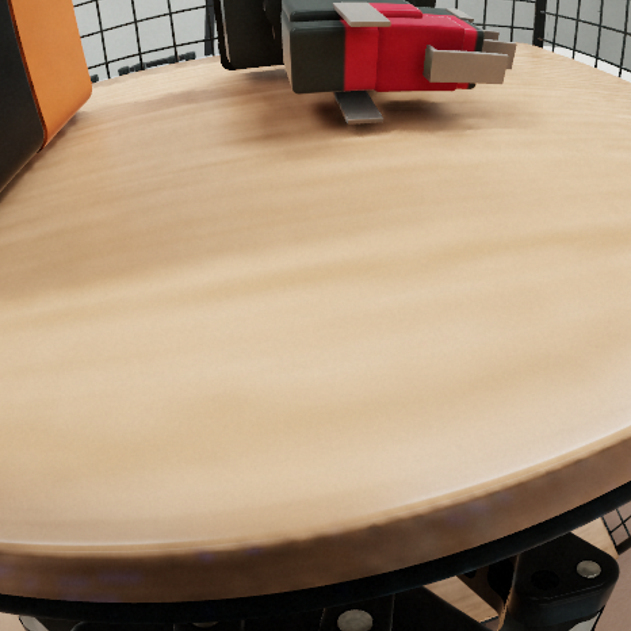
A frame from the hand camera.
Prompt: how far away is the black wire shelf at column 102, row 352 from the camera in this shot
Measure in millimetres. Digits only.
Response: 29

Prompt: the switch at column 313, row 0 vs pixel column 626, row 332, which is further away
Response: switch at column 313, row 0

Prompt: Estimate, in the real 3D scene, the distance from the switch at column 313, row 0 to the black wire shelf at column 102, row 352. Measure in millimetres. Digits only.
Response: 57

